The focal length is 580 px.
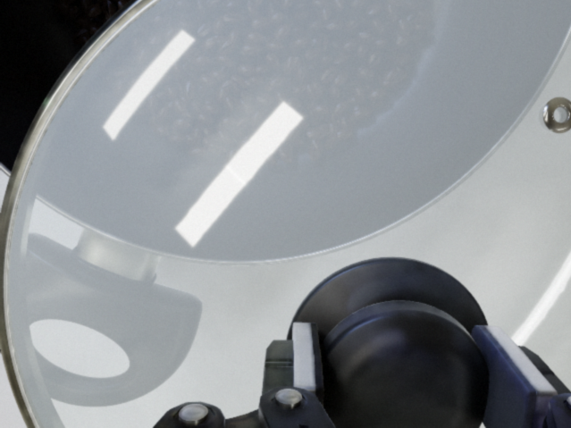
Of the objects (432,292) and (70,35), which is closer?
(432,292)

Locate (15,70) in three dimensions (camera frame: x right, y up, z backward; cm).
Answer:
(-12.3, 6.6, -26.4)

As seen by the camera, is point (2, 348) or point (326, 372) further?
point (2, 348)

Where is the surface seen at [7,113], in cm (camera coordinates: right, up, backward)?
(-11.5, 4.2, -23.9)

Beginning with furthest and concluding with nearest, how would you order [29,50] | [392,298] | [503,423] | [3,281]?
[29,50]
[3,281]
[392,298]
[503,423]

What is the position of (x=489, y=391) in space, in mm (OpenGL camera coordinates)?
(51, -45, -145)

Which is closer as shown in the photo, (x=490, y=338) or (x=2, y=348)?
(x=490, y=338)

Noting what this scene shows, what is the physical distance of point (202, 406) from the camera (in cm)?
11.0

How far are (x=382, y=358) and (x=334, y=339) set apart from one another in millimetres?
13

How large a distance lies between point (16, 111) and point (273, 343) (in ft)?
0.547

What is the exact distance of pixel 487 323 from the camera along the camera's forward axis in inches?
6.42

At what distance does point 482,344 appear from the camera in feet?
0.495

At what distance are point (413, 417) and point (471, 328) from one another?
0.108 feet

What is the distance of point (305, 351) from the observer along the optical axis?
138mm

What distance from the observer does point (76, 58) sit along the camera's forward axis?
0.168m

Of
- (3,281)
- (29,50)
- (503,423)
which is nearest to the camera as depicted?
(503,423)

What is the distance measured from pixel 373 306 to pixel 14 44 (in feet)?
0.720

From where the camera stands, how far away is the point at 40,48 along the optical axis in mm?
285

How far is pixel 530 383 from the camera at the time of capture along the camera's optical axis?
12.6 cm

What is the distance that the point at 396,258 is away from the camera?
0.523ft

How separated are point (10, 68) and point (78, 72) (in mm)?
114

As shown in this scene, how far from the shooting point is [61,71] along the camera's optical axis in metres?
0.291

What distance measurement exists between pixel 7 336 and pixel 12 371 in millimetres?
13
